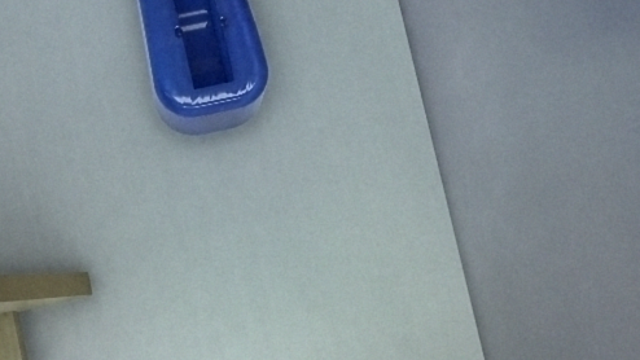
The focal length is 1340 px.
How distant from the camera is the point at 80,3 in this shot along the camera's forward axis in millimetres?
700

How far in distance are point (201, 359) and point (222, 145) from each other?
0.112 m

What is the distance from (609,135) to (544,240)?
0.346 ft

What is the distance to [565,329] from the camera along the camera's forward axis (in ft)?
1.822

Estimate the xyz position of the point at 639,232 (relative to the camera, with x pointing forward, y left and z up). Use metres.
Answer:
(0.452, -0.107, -0.018)

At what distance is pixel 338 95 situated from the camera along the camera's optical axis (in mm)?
710

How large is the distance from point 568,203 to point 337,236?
0.203 metres

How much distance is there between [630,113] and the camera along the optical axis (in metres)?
0.437

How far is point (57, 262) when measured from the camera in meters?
0.682

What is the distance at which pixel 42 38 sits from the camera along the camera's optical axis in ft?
2.282

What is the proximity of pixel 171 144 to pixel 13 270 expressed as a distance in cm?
10.4

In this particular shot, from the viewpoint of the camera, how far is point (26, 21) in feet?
2.283

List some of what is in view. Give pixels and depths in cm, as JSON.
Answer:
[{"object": "blue tape dispenser", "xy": [204, 35], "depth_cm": 69.8}]

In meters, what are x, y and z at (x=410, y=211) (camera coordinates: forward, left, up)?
(0.706, -0.047, -0.017)

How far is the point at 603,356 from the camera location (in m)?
0.516
